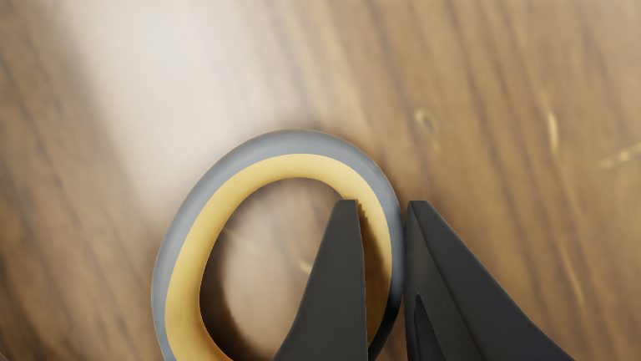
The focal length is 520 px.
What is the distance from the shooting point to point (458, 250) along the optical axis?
0.226ft

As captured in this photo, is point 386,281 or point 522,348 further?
point 386,281

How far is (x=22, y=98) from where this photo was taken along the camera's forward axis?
95 mm

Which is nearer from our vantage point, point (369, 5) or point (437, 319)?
point (437, 319)

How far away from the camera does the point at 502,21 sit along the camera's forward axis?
97mm

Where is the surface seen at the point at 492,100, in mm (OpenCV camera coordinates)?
(33, -15, 99)

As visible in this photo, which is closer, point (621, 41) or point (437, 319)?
point (437, 319)

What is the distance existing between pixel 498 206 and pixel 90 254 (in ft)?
0.259

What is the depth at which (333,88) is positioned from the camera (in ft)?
0.319

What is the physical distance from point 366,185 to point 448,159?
2.4 cm

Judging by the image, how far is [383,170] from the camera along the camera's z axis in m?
0.100

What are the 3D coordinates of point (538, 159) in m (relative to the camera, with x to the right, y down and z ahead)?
(0.042, -0.004, 0.100)

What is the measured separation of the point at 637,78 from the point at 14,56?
116 mm

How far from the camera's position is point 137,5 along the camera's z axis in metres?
0.094

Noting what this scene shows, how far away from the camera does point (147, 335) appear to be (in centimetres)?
10.2

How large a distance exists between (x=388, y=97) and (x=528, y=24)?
1.15 inches

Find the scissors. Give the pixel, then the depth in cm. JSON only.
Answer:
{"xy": [206, 204], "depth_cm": 8.2}

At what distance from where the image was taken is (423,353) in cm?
7.8
